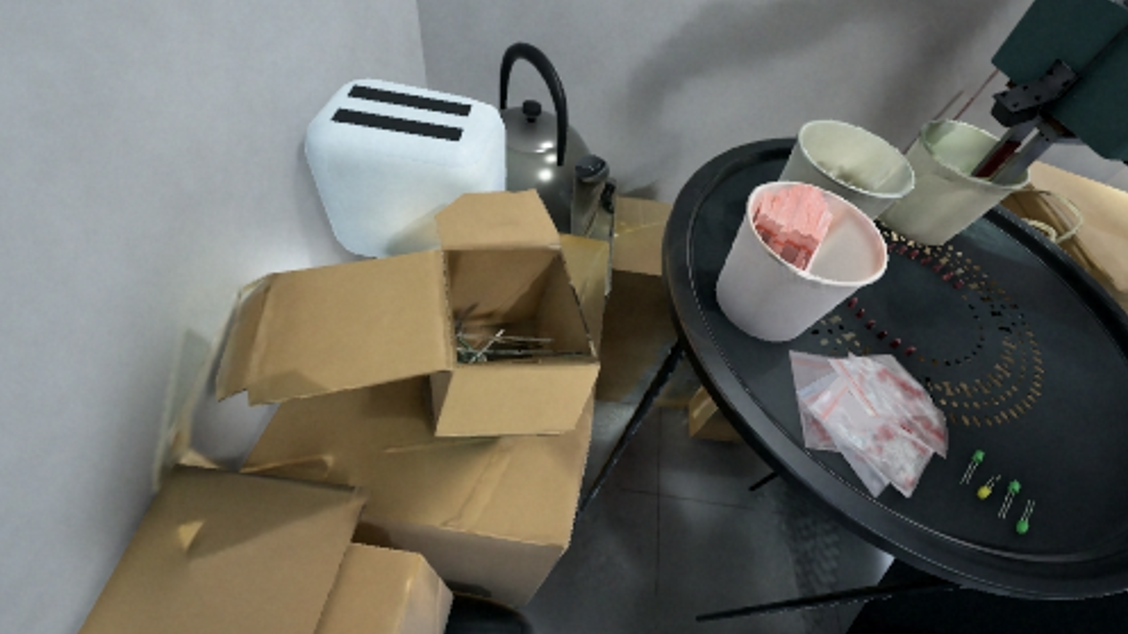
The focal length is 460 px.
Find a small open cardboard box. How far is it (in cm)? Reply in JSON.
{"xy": [492, 246], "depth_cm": 38.4}
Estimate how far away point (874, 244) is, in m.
0.345
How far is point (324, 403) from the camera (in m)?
0.402
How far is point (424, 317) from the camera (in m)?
0.334
